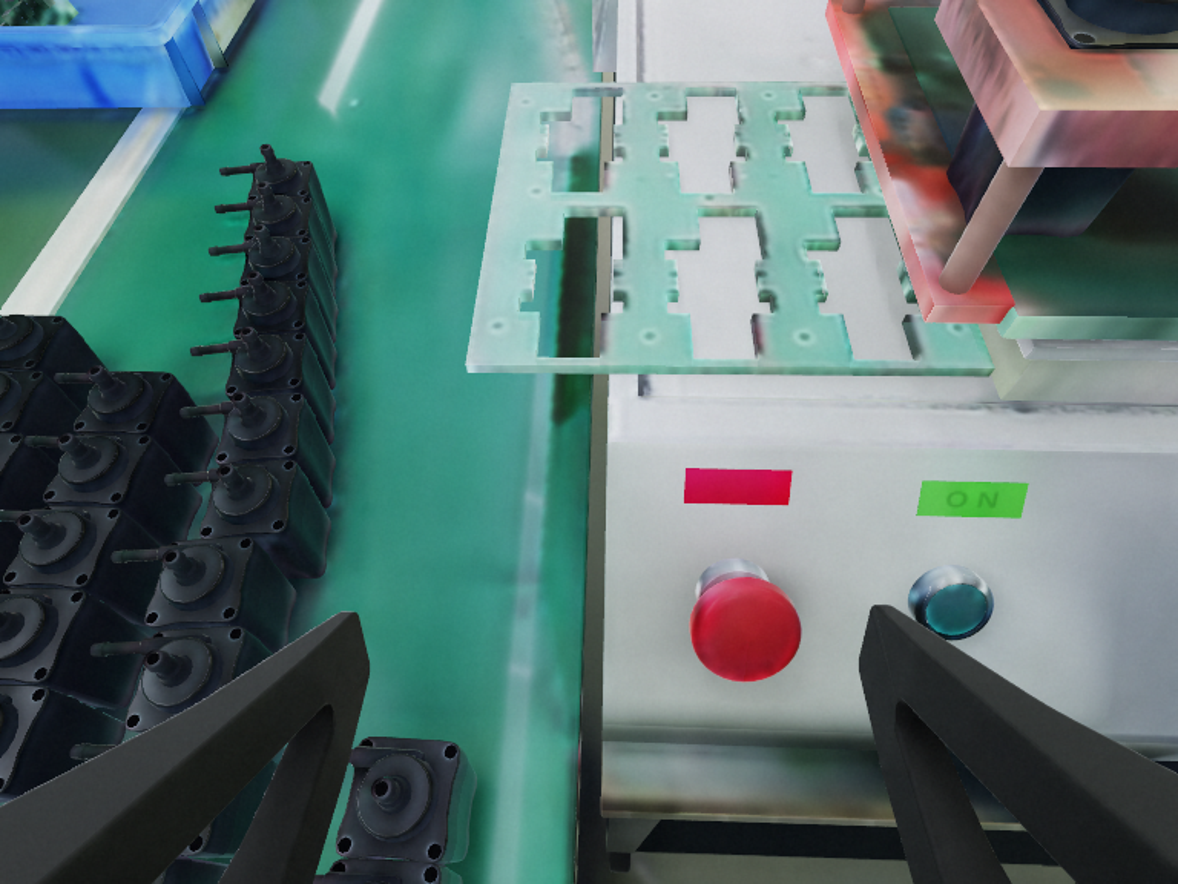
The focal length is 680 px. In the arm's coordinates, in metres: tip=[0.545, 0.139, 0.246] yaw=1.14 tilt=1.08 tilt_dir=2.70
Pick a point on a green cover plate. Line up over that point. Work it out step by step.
Green cover plate: at (626, 188)
Where the gripper would land: (604, 797)
Gap right in the image ~ 0.006 m
Gap up in the image ~ 0.241 m
Image right, in the arm's axes = (cos(yaw), sin(yaw)) = (cos(1.14), sin(1.14)) = (0.418, 0.909)
Image up, in the arm's axes = (-sin(yaw), cos(yaw)) = (-0.909, 0.418)
Move = gap right * image right + gap up * image up = 0.006 * (0.418, 0.909) + 0.241 * (-0.909, 0.418) = (-0.217, 0.106) m
New position = tip + move = (0.545, 0.139) + (-0.217, 0.106) = (0.328, 0.245) m
Distance to move = sqrt((-0.217)**2 + 0.106**2) = 0.242 m
Lined up before moving (within 0.02 m)? 0.242 >= 0.02, so no
